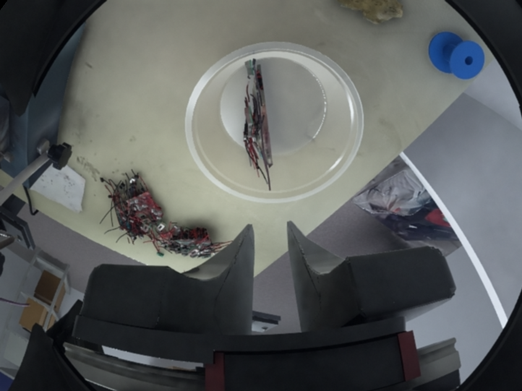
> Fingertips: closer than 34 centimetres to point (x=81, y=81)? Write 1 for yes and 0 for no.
1
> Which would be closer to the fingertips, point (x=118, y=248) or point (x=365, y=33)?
point (x=365, y=33)
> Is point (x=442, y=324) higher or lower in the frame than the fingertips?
lower
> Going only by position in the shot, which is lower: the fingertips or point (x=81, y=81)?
the fingertips
